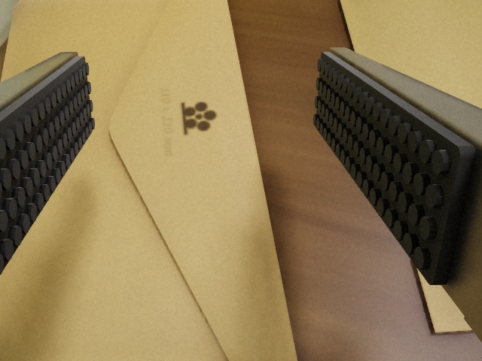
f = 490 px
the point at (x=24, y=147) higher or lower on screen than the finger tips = lower
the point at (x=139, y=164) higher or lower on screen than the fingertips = lower
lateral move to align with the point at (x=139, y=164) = 2.3 cm left
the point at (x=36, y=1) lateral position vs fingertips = 8.4 cm left
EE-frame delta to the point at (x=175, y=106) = 1.1 cm left, 2.1 cm down, 6.2 cm forward
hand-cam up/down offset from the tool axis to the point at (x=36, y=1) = 1.4 cm up
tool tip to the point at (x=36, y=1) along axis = 13.4 cm
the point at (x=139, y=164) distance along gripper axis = 3.9 cm
